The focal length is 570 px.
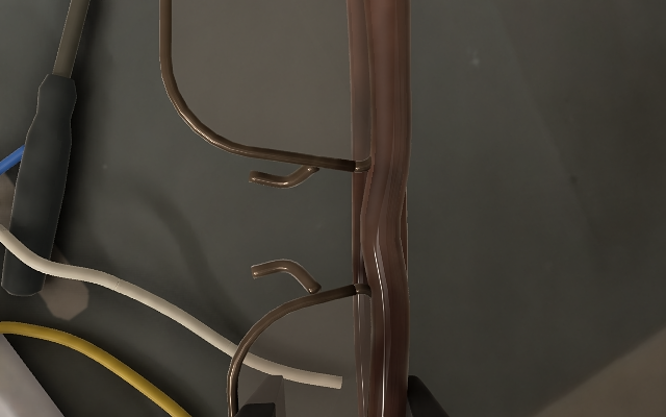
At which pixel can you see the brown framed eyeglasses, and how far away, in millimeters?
(293, 66), 87 millimeters

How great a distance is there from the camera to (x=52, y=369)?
0.575 ft

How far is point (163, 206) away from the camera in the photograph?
0.174 meters

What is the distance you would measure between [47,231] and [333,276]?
0.276 ft

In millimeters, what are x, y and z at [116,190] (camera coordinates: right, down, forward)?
(-66, -6, 174)

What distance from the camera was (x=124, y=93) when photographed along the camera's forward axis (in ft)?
0.568

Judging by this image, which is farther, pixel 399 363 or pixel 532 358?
pixel 532 358

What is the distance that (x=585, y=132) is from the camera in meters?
0.172

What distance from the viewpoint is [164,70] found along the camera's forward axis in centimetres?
8.3

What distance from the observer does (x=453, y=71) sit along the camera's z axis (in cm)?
17.2

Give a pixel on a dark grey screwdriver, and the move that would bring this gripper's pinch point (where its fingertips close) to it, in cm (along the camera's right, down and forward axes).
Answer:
[56, 144], offset (-8.0, -5.5, 5.4)

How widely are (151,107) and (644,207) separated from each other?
0.151 m

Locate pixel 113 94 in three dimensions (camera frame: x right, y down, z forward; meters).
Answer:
(-0.066, -0.034, 0.173)

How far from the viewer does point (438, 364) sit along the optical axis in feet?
0.572

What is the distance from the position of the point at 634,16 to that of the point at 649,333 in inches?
3.74

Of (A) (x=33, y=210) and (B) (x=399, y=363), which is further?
(A) (x=33, y=210)

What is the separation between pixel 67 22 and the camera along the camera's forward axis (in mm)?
165

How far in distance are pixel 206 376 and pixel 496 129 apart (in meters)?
0.115
